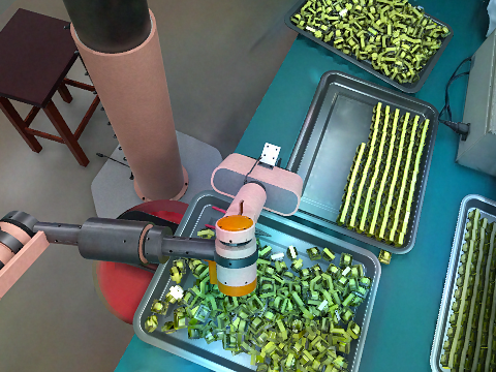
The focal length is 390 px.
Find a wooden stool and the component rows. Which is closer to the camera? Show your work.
Wooden stool: pixel (14, 60), depth ~ 121.8 cm
Component rows: pixel (397, 240), depth ~ 77.5 cm
Compare the depths: 77.5 < 121.8
Closer: component rows
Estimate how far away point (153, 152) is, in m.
1.179
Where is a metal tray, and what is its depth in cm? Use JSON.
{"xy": [422, 74], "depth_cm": 97.0}
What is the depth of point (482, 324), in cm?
71.7
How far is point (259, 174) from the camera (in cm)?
63.4
